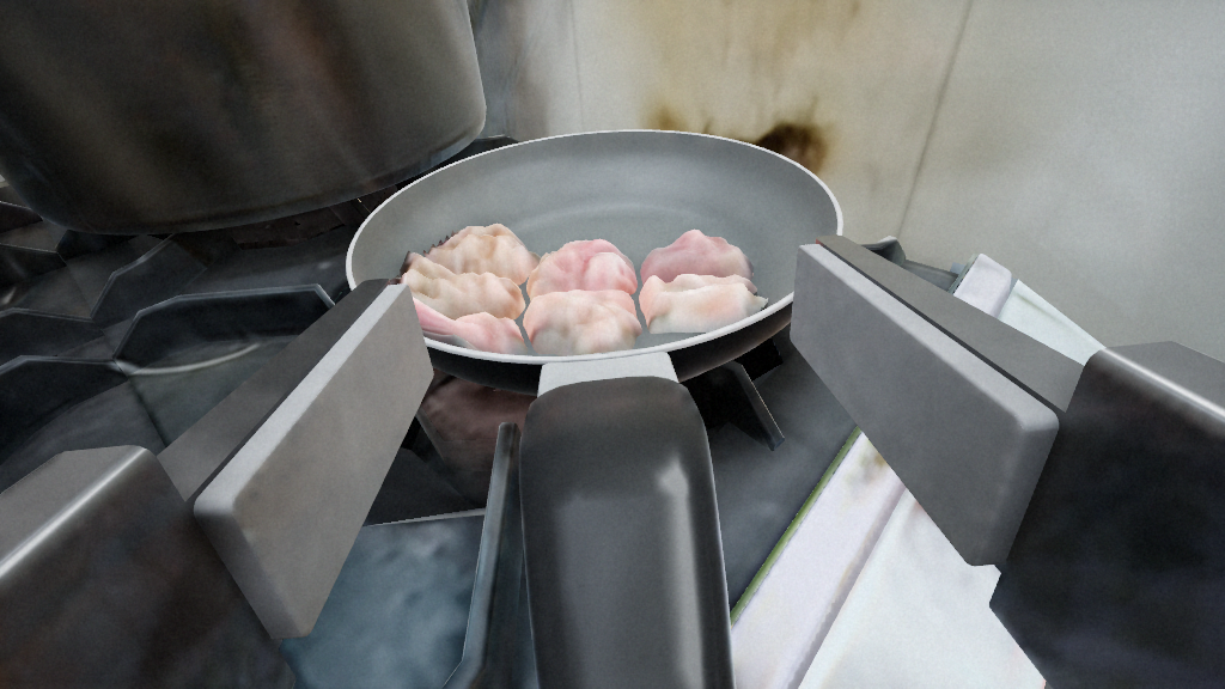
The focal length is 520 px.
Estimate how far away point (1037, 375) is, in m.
0.045
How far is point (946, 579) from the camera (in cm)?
15.5
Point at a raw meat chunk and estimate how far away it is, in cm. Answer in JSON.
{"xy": [688, 293], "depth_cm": 19.0}
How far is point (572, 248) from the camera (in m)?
0.223
